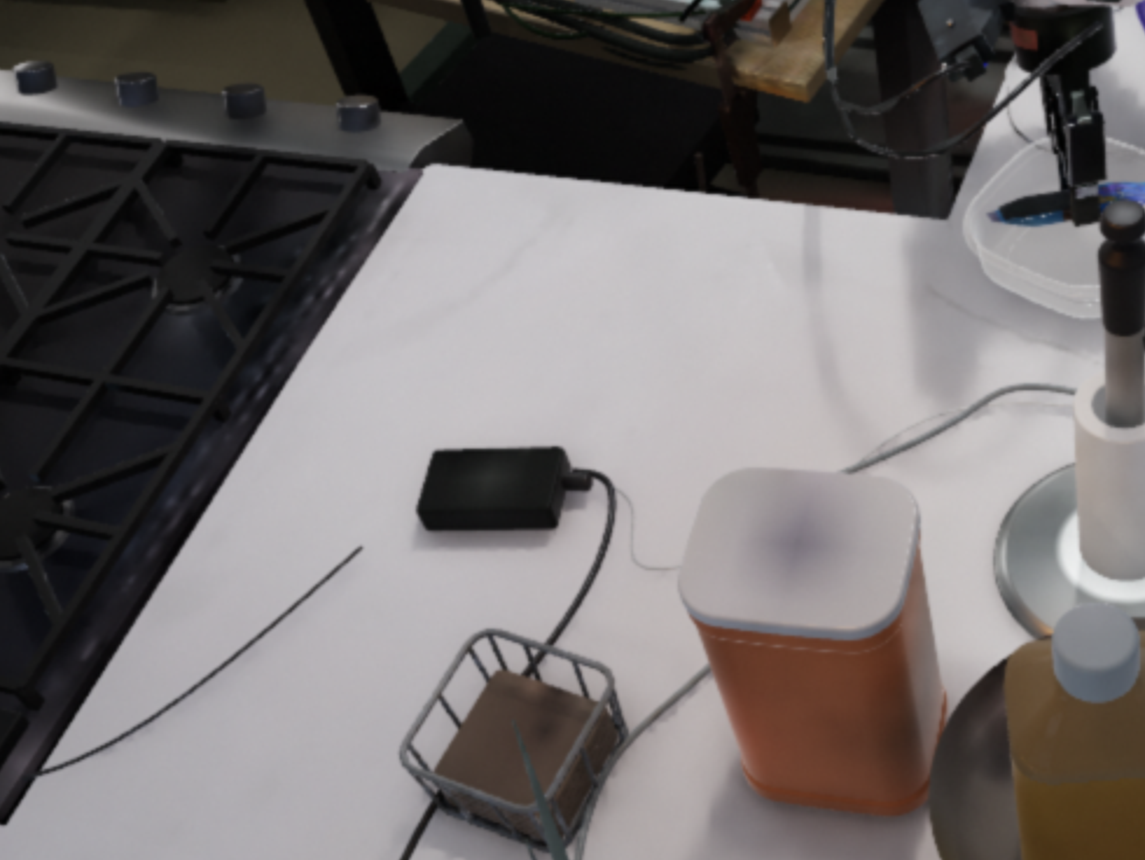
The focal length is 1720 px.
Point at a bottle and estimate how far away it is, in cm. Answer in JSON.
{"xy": [1069, 730], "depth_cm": 89.9}
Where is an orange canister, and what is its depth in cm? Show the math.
Position in the image: (814, 695)
Edges: (708, 658), (932, 625)
Apparent size = sqrt((932 - 708)^2 + (658 - 625)^2) = 226 px
Real size: about 14.4 cm
Depth = focal length * real size / apparent size = 1720 * 14.4 / 226 = 109.6 cm
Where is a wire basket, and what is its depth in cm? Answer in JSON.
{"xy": [419, 779], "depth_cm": 114.8}
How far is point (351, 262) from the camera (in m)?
1.557
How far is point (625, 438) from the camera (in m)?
1.368
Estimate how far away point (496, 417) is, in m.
1.409
